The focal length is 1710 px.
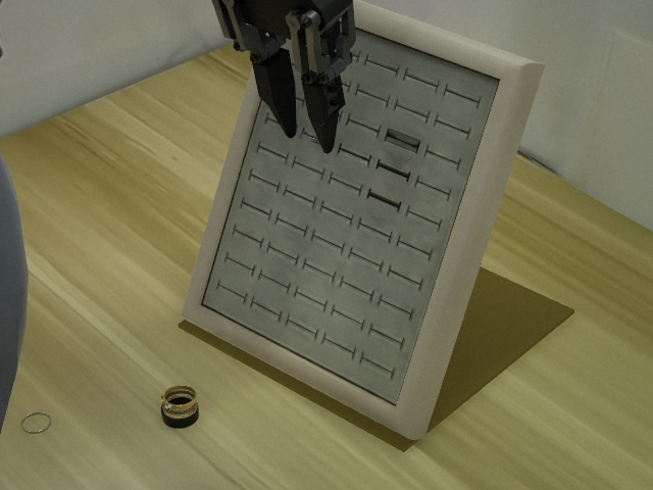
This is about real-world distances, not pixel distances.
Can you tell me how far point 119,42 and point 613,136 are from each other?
425 millimetres

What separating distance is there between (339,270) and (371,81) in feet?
0.384

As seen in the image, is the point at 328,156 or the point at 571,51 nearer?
the point at 328,156

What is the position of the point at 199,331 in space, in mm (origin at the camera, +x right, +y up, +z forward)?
(-83, -57, 1120)

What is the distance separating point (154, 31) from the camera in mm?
1403

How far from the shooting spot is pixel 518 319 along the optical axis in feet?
3.652

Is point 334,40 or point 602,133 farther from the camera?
point 602,133

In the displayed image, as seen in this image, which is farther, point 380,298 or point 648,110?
point 648,110

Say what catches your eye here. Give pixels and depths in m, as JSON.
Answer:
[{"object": "ornate gold ring", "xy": [168, 405], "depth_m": 1.039}, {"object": "black wide ring", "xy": [187, 421], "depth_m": 1.044}]

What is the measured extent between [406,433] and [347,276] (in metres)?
0.104

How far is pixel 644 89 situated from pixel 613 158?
63mm

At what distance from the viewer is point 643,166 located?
117.6 centimetres

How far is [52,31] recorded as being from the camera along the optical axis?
1.342 metres

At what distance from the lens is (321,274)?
3.464 ft

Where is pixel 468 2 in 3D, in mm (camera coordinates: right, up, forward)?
(107, 183, 1288)

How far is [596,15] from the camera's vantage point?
1178 millimetres

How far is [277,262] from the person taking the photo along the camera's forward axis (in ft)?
3.536

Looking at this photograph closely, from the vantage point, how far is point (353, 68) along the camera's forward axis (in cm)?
104.4
